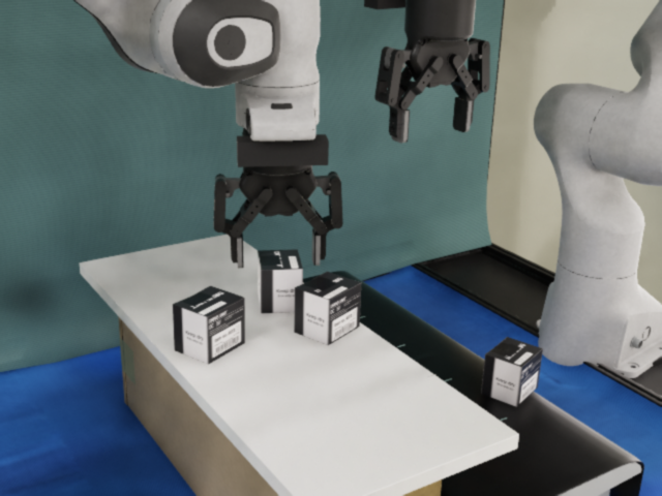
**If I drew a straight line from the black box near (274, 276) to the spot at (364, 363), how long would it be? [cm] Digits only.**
15.3

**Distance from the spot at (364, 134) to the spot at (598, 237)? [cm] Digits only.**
43.3

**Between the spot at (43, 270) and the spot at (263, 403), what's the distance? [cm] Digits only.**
53.3

